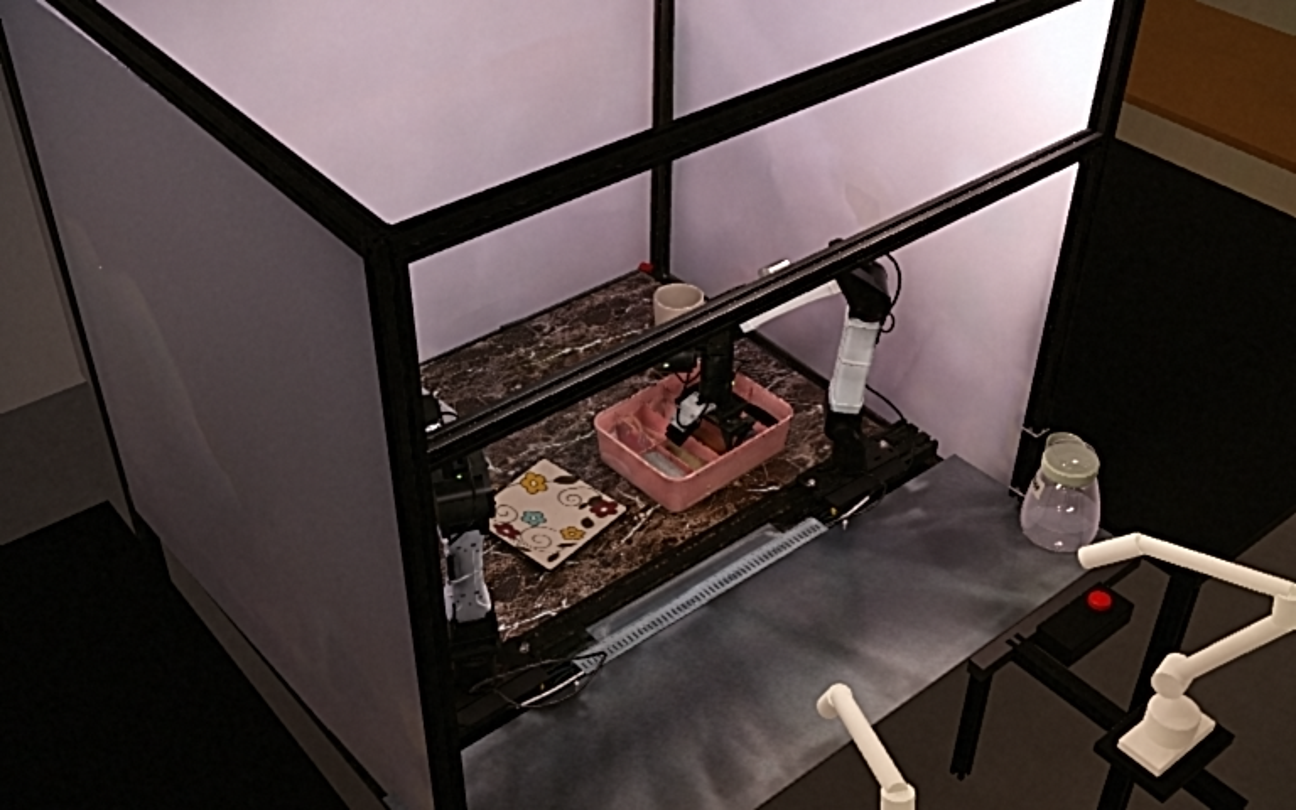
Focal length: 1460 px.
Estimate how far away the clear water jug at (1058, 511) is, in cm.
232.9
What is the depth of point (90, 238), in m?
2.10
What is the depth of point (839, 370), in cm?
245.0
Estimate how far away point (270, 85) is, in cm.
237.8
